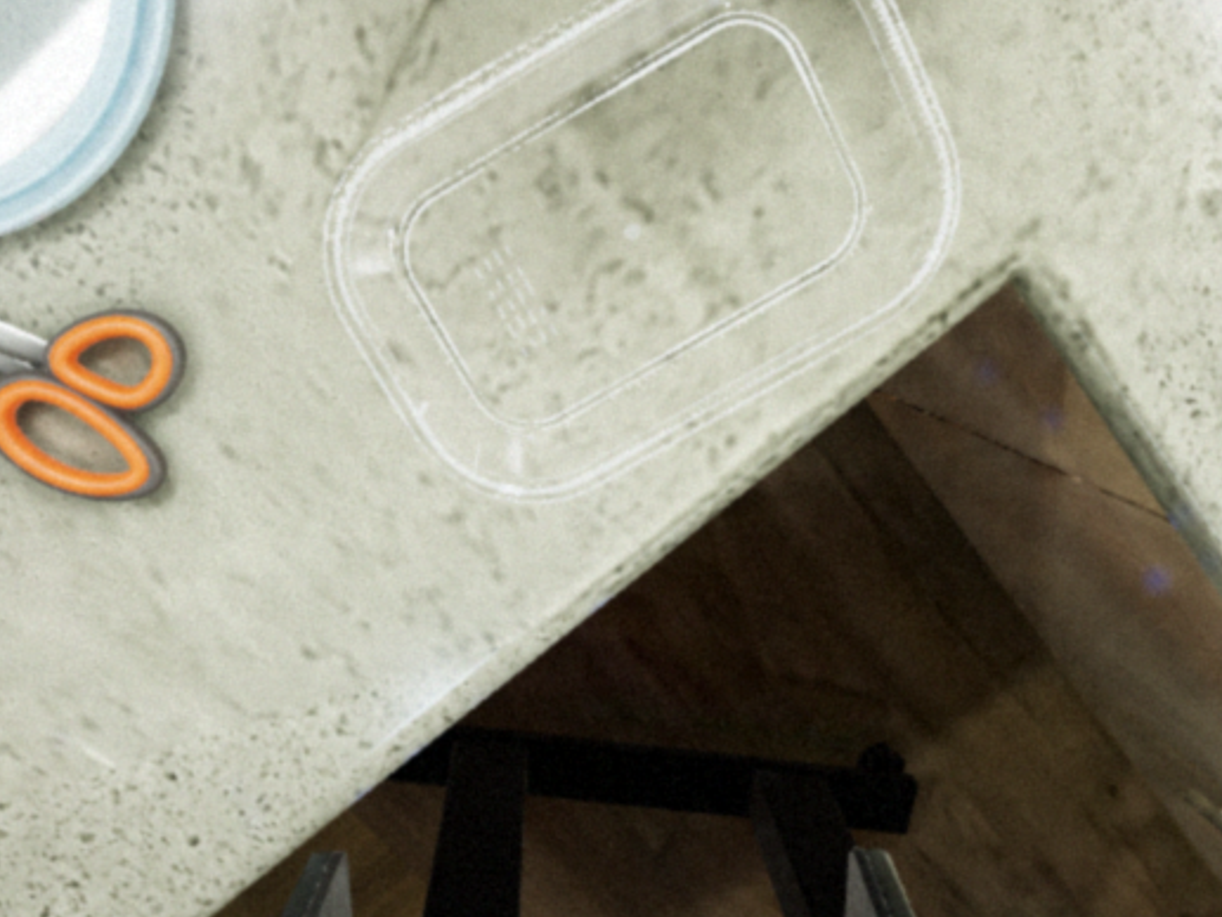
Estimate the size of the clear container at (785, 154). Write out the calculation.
True span ≈ 19.5 cm
Edge pixels: (376, 379), (916, 54)
Apparent span = √((916 - 376)² + (379 - 54)²) = 630 px
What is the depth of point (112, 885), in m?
0.47
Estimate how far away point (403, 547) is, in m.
0.43
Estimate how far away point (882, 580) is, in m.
1.35
